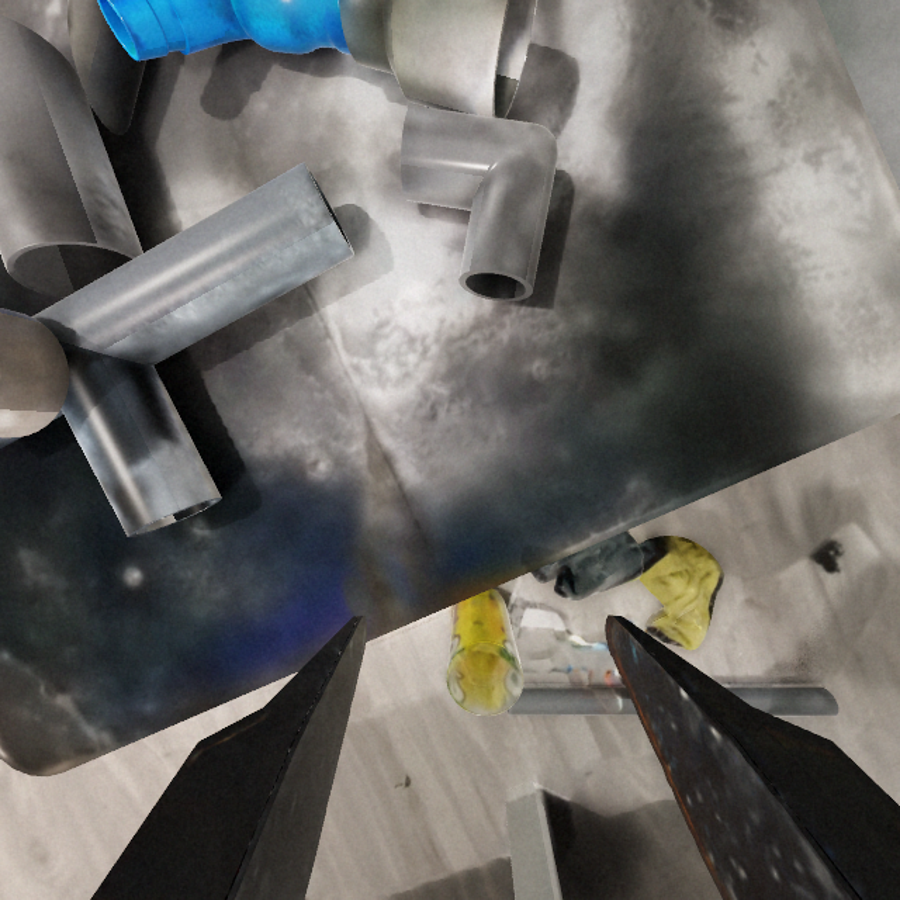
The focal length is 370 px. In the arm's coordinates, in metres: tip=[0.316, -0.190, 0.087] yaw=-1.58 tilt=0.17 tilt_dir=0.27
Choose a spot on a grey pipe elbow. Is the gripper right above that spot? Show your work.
Grey pipe elbow: pixel (525, 156)
Where the gripper would land: (476, 528)
Gap right in the picture ≈ 0.016 m
Gap up in the picture ≈ 0.132 m
Picture right, in the arm's axes = (cos(yaw), sin(yaw)) = (cos(-1.58), sin(-1.58)) = (-0.009, -1.000)
Picture up, in the arm's axes = (-sin(yaw), cos(yaw)) = (1.000, -0.009)
Move = gap right × picture right + gap up × picture up = 0.016 × (-0.009, -1.000) + 0.132 × (1.000, -0.009) = (0.132, -0.017) m
New position = tip + move = (0.316, -0.190) + (0.132, -0.017) = (0.448, -0.207) m
Distance to move = √(0.132² + (-0.017)²) = 0.133 m
Lined up (within 0.02 m)? 0.133 ≥ 0.02, so no
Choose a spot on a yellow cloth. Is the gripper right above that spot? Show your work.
Yellow cloth: pixel (668, 580)
Where the gripper would land: (476, 528)
Gap right in the picture ≈ 0.220 m
Gap up in the picture ≈ -0.123 m
Picture right, in the arm's axes = (cos(yaw), sin(yaw)) = (cos(-1.58), sin(-1.58)) = (-0.009, -1.000)
Picture up, in the arm's axes = (-sin(yaw), cos(yaw)) = (1.000, -0.009)
Move = gap right × picture right + gap up × picture up = 0.220 × (-0.009, -1.000) + (-0.123) × (1.000, -0.009) = (-0.125, -0.219) m
New position = tip + move = (0.316, -0.190) + (-0.125, -0.219) = (0.191, -0.409) m
Distance to move = √((-0.125)² + (-0.219)²) = 0.252 m
Lined up (within 0.02 m)? 0.252 ≥ 0.02, so no
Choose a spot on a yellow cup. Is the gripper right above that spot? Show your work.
Yellow cup: pixel (495, 681)
Where the gripper would land: (476, 528)
Gap right in the picture ≈ 0.023 m
Gap up in the picture ≈ -0.192 m
Picture right, in the arm's axes = (cos(yaw), sin(yaw)) = (cos(-1.58), sin(-1.58)) = (-0.009, -1.000)
Picture up, in the arm's axes = (-sin(yaw), cos(yaw)) = (1.000, -0.009)
Move = gap right × picture right + gap up × picture up = 0.023 × (-0.009, -1.000) + (-0.192) × (1.000, -0.009) = (-0.192, -0.021) m
New position = tip + move = (0.316, -0.190) + (-0.192, -0.021) = (0.124, -0.211) m
Distance to move = √((-0.192)² + (-0.021)²) = 0.193 m
Lined up (within 0.02 m)? 0.193 ≥ 0.02, so no
